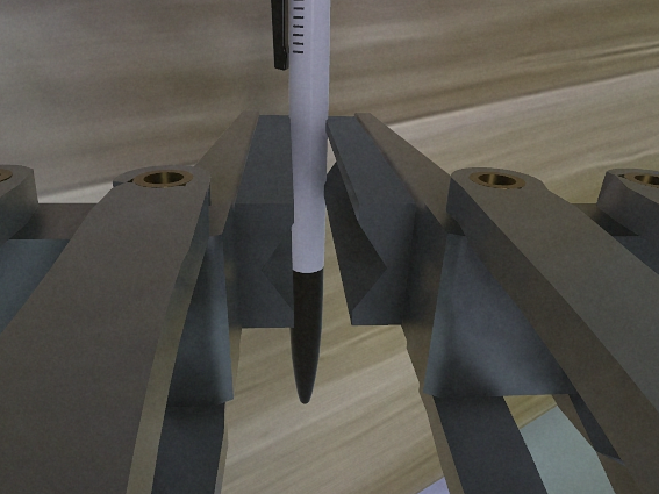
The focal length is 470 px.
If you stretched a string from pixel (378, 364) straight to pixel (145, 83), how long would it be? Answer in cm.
Roughly 20.6 cm in a straight line.
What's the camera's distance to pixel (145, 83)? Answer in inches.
6.5 in.
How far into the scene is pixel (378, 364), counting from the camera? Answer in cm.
The depth is 29.1 cm.
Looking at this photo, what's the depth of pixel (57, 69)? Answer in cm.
Around 15.0 cm.
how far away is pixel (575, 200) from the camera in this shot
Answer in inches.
It's about 13.0 in away.
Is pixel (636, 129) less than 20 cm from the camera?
No.
